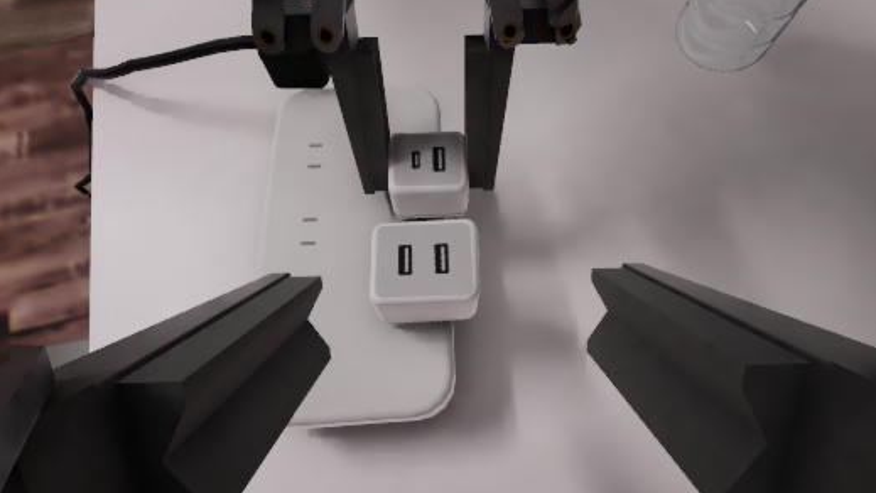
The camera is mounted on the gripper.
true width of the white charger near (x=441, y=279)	0.041m
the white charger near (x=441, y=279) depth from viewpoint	0.163m
